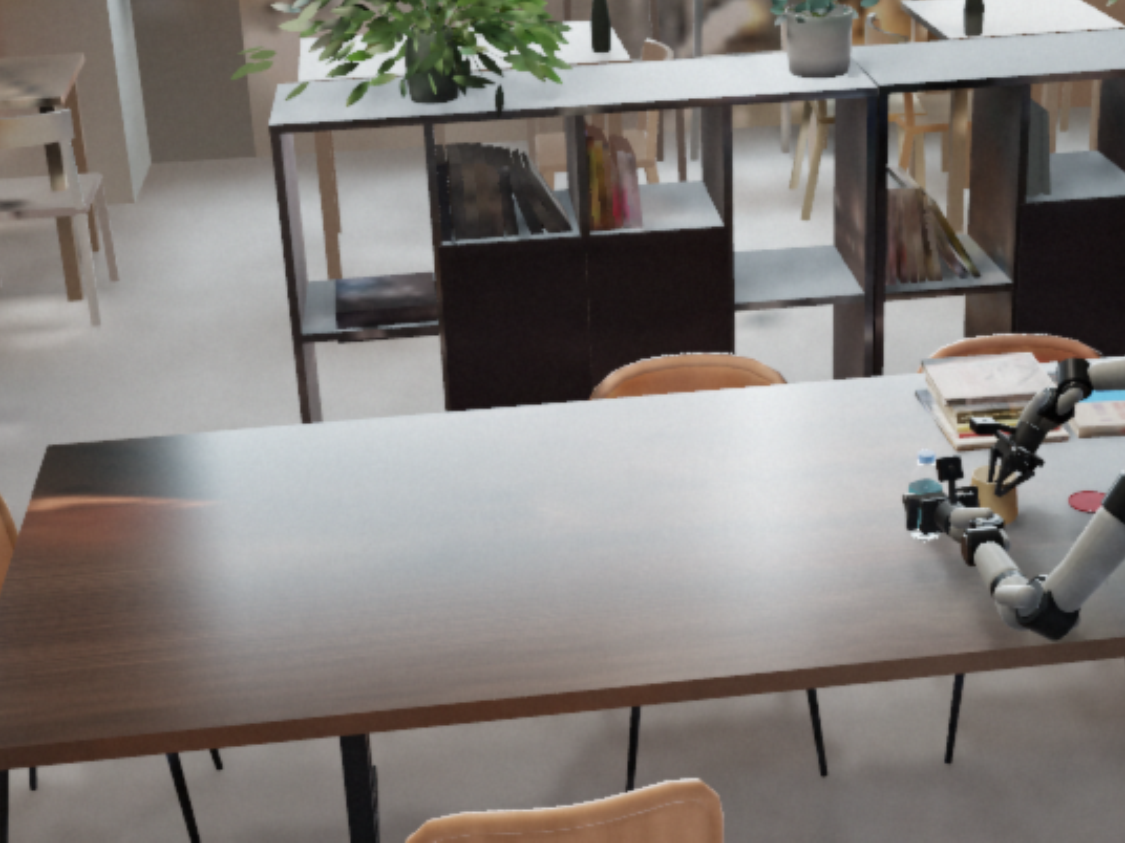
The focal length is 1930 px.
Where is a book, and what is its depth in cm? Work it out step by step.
Location: (1025, 370)
Edge pixels: (929, 383), (1047, 375)
Apparent size = √((1047 - 929)² + (383 - 375)²) = 118 px
Real size ≈ 24.9 cm
Distance = focal length × real size / apparent size = 1930 × 24.9 / 118 = 407.3 cm
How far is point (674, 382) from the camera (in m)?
4.315
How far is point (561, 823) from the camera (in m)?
2.758
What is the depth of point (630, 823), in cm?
280.9
